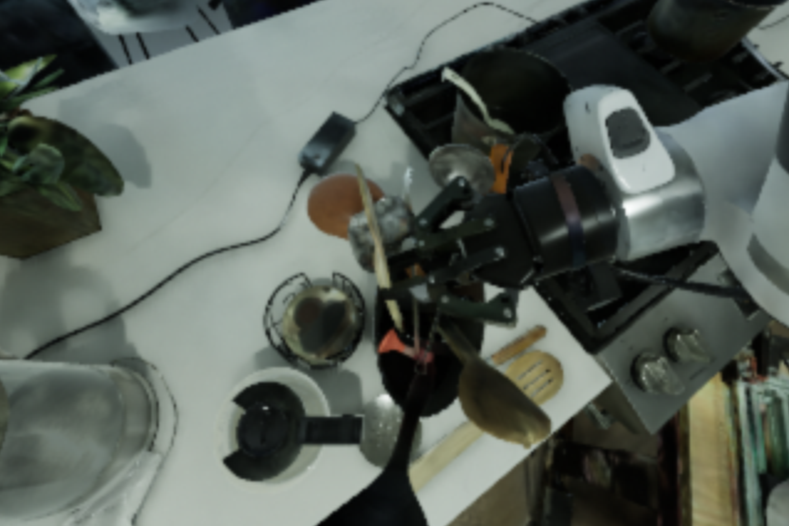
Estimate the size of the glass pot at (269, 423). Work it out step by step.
Physical size ~ 12.3 cm
Edge pixels: (249, 375), (309, 471)
Size in the image = sqrt((309 - 249)**2 + (471 - 375)**2) = 113 px
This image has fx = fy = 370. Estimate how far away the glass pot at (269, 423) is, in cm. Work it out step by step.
Distance from the camera = focal length * physical size / size in the image = 370 * 12.3 / 113 = 40.3 cm
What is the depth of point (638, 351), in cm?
53.1
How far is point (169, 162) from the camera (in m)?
0.63
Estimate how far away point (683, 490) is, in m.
0.65
